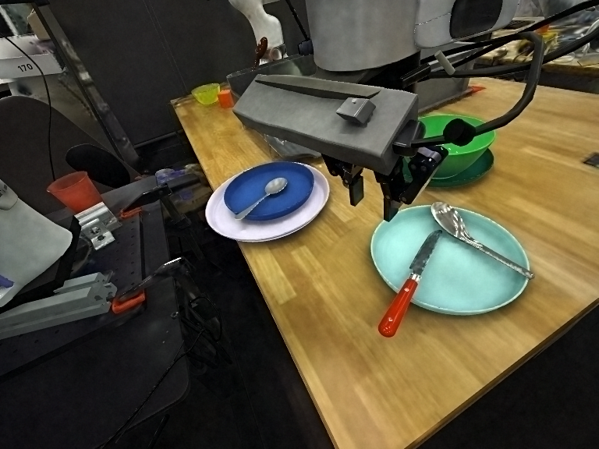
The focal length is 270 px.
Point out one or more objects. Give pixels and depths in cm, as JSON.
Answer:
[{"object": "silver spoon", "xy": [449, 226], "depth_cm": 39.6}, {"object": "yellow-green bowl", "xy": [207, 96], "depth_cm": 110.3}, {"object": "red cup", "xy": [71, 192], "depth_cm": 55.2}, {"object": "knife", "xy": [425, 251], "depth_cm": 36.5}]

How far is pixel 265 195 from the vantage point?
0.525m

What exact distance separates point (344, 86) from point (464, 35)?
89 mm

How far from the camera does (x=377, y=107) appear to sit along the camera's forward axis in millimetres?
144

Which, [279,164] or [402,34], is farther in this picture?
[279,164]

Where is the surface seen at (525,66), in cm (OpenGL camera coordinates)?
(12.8, 8.9, -15.0)

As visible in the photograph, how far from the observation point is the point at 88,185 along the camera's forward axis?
1.892 feet

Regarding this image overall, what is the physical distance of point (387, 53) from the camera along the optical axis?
170mm

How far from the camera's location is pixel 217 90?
1118 millimetres

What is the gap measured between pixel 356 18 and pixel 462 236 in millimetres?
333

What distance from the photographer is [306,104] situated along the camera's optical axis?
6.86 inches

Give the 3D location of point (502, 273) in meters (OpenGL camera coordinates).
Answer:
(0.255, -0.061, -0.333)

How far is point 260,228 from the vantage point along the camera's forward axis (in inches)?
18.79

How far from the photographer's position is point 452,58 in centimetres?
66.9

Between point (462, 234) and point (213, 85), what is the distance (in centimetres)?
118.1

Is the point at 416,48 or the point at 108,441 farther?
the point at 108,441

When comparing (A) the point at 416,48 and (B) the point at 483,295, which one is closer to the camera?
(A) the point at 416,48
